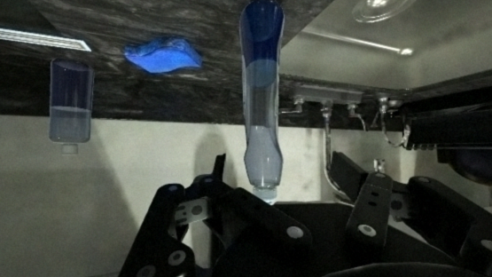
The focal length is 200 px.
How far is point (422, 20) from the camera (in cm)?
48.6
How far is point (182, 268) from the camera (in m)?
0.063
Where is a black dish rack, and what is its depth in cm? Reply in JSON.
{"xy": [446, 121], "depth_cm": 61.7}
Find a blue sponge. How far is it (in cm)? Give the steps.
Pixel: (154, 59)
Edges: (128, 59), (194, 50)
Size in pixels = sqrt((194 - 128)^2 + (59 - 50)^2) = 67 px
Actual size ≈ 11.2 cm
Depth = focal length * actual size / size in pixels = 200 * 11.2 / 67 = 33.4 cm
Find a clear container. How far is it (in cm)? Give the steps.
Pixel: (69, 113)
Edges: (70, 144), (72, 60)
Size in pixels = sqrt((72 - 70)^2 + (144 - 60)^2) = 84 px
Actual size ≈ 16.1 cm
Depth = focal length * actual size / size in pixels = 200 * 16.1 / 84 = 38.3 cm
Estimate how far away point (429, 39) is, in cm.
55.6
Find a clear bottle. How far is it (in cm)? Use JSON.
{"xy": [257, 41], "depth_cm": 21.3}
